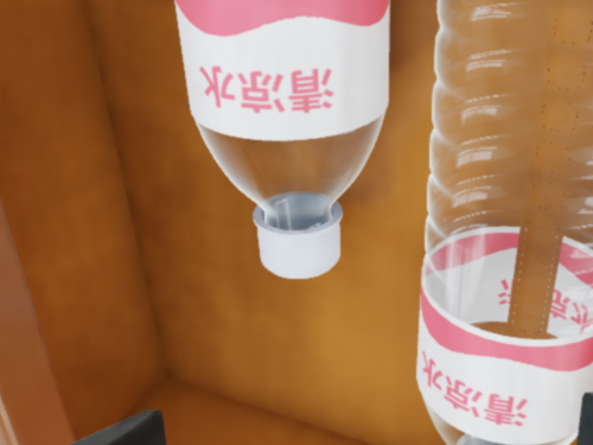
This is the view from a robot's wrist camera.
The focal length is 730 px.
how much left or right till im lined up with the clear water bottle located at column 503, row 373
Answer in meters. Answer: Right by 0.041 m.
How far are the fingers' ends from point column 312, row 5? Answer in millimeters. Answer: 122 mm.
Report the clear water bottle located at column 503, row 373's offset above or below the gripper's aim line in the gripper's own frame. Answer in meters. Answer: Down by 0.038 m.
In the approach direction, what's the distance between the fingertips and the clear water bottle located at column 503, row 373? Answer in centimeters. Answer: 8.6 cm.
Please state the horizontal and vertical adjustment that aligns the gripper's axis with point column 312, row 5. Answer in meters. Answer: Left by 0.016 m; up by 0.069 m.
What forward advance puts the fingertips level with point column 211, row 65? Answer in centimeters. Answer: 10.7 cm.
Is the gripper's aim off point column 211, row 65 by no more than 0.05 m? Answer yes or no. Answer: No.
